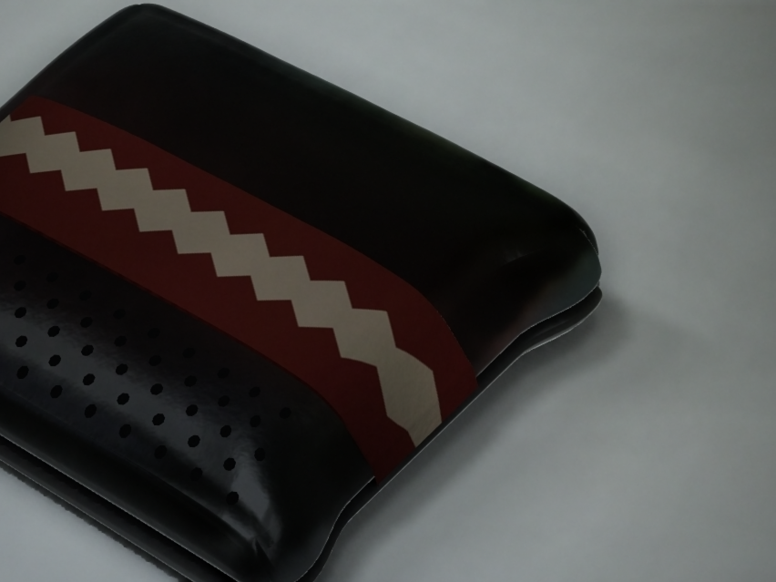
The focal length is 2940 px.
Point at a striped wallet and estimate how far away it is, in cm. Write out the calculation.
Pixel: (229, 344)
Endpoints: (78, 509), (343, 88)
Apparent size = √((343 - 78)² + (509 - 88)²) = 497 px
Physical size ≈ 8.7 cm
Depth = focal length × physical size / apparent size = 2940 × 8.7 / 497 = 51.5 cm
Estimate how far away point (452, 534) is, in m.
0.47
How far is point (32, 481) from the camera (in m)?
0.49
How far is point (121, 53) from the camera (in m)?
0.52
